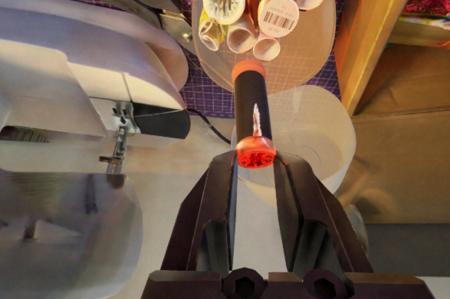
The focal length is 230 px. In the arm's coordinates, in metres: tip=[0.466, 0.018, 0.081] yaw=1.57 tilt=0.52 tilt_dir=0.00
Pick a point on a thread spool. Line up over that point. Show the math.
Thread spool: at (285, 12)
Spot straight below the gripper: (253, 6)
Gap right in the picture ≈ 0.012 m
Gap up in the picture ≈ 0.031 m (measured in the arm's xy plane; from this camera angle, the point appears below the landing spot)
Picture right, in the arm's axes = (cos(yaw), sin(yaw)) = (cos(1.57), sin(1.57)) = (0.001, 1.000)
Picture up, in the arm's axes = (-sin(yaw), cos(yaw)) = (-1.000, 0.001)
Move = gap right × picture right + gap up × picture up = 0.012 × (0.001, 1.000) + 0.031 × (-1.000, 0.001) = (-0.031, 0.012) m
New position = tip + move = (0.466, 0.018) + (-0.031, 0.012) = (0.435, 0.030) m
Distance to move = √((-0.031)² + 0.012²) = 0.033 m
Lined up before the move (within 0.02 m)? 0.033 ≥ 0.02, so no
